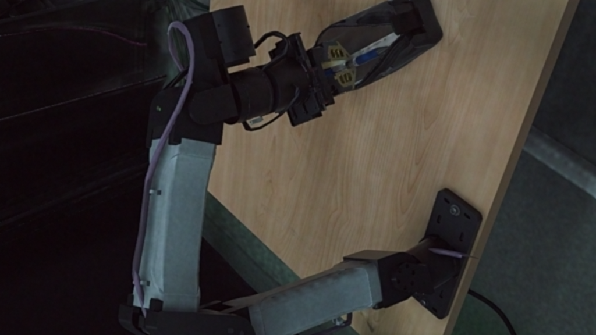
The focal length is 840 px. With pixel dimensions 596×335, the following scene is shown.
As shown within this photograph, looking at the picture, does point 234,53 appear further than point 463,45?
No

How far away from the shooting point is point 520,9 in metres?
0.93

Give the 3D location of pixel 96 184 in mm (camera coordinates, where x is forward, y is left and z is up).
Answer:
(2360, 564, -48)

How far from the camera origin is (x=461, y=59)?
1.01 m

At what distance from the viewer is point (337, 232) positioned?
4.346 feet

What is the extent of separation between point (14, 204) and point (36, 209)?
0.228ft

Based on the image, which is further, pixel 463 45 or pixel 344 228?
pixel 344 228

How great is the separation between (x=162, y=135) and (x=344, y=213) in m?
0.48

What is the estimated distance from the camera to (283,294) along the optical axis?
96.5cm

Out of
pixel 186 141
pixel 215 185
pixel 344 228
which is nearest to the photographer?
pixel 186 141

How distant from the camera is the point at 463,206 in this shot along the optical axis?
1.08 metres

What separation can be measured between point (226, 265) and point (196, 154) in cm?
159.6

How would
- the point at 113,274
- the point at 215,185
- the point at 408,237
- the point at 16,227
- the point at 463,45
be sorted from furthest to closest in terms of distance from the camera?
the point at 113,274, the point at 16,227, the point at 215,185, the point at 408,237, the point at 463,45

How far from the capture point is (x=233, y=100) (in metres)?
0.91

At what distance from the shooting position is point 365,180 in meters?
1.23

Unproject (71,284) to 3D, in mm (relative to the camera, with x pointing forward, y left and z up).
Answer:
(2331, 626, -323)

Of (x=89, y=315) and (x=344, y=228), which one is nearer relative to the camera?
(x=344, y=228)

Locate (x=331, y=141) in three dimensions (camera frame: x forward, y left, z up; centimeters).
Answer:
(126.0, -5.0, 3.9)

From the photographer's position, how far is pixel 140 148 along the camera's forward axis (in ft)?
8.22

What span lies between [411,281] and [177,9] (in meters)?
1.74

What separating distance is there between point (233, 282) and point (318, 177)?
45.19 inches

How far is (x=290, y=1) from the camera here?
48.20 inches

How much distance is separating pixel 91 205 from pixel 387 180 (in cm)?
139.9
